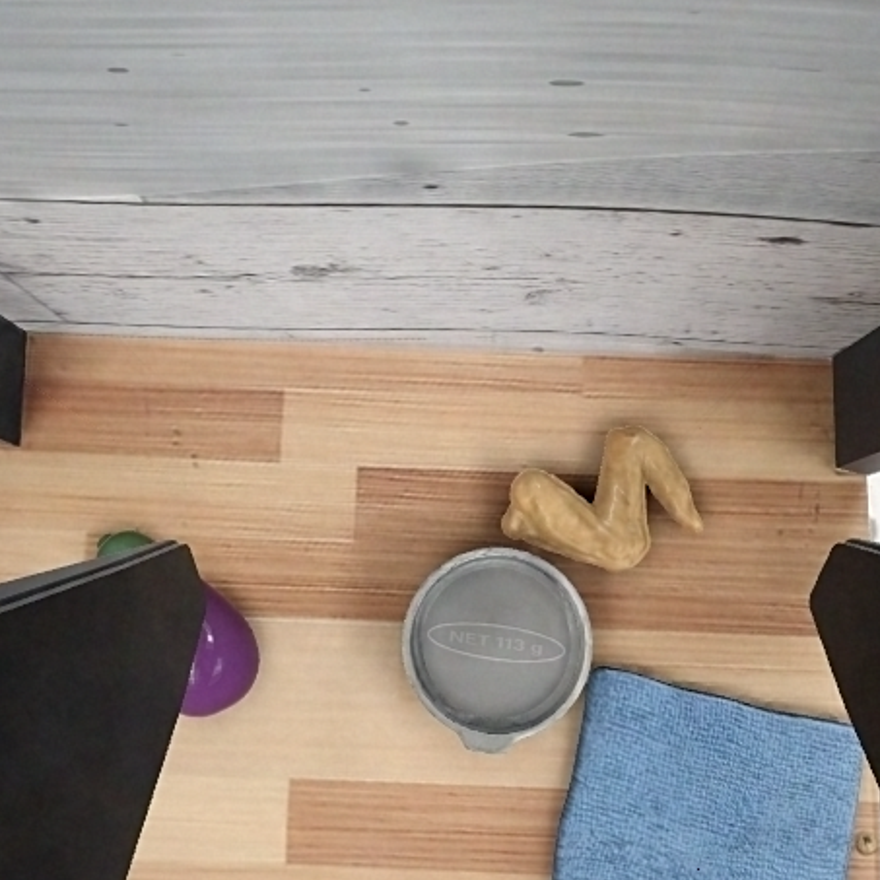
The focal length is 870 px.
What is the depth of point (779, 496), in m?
0.342
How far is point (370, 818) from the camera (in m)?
0.324
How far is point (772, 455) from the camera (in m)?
0.345
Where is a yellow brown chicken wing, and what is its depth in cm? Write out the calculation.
Position in the image: (603, 523)
Endpoints: (528, 542), (679, 470)
Apparent size = √((679 − 528)² + (542 − 470)²) = 167 px
Actual size ≈ 6.3 cm
Depth = focal length × actual size / apparent size = 870 × 6.3 / 167 = 32.8 cm
